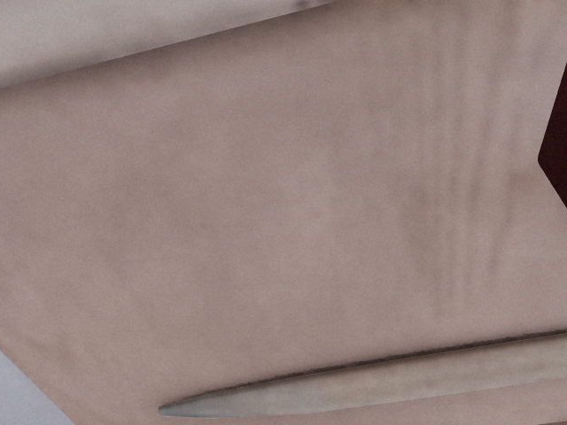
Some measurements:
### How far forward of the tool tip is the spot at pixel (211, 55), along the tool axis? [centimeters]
Approx. 8.8cm.

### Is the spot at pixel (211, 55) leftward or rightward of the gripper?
Left, judging by the image.

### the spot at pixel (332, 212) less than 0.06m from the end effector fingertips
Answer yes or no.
no

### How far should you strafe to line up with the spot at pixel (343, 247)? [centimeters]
2.6cm to the right.

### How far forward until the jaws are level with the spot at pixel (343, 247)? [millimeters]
93mm more.

